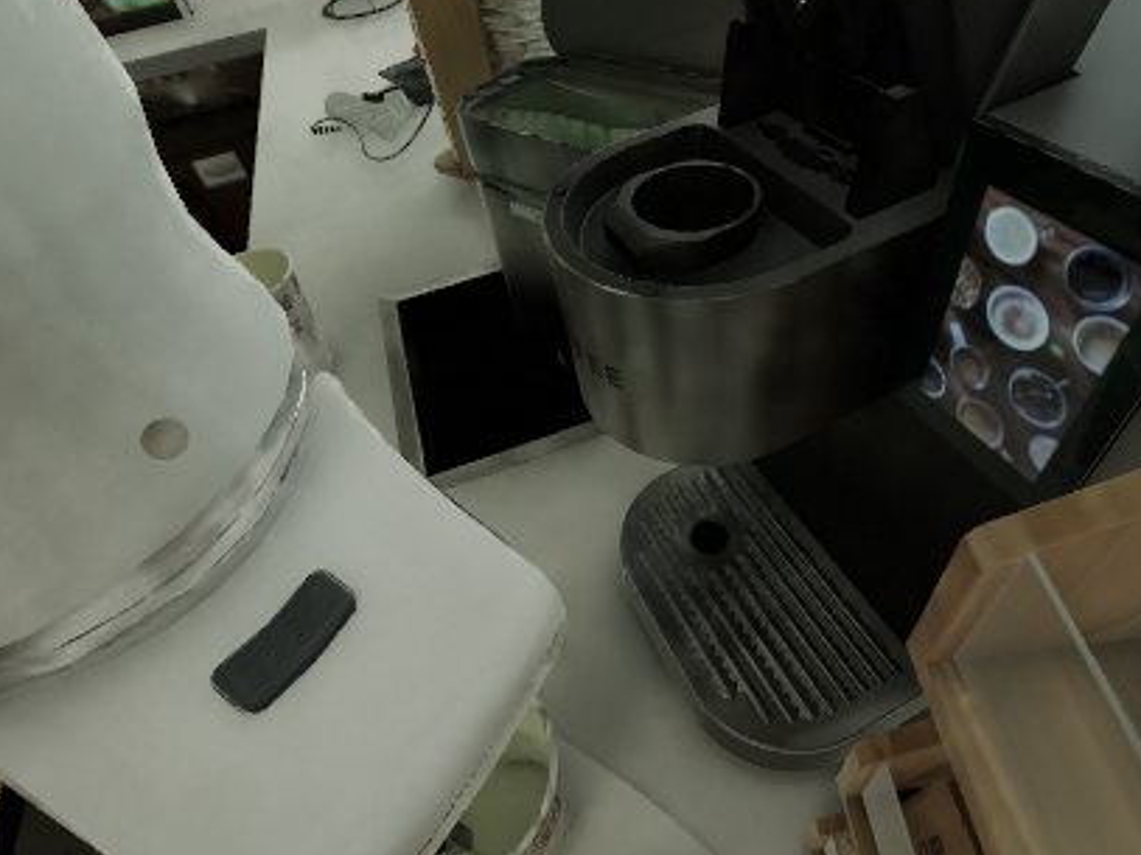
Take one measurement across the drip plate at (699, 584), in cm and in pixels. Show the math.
Physical size ≈ 19.8 cm
Edge pixels: (645, 486), (854, 739)
Apparent size = √((854 - 645)² + (739 - 486)²) = 328 px
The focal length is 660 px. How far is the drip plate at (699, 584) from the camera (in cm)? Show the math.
Distance from the camera = focal length · physical size / apparent size = 660 · 19.8 / 328 = 39.8 cm
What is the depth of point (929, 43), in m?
0.186
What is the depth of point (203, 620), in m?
0.099
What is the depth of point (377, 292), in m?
0.734
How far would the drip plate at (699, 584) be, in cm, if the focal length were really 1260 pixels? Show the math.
Distance from the camera = focal length · physical size / apparent size = 1260 · 19.8 / 328 = 76.1 cm
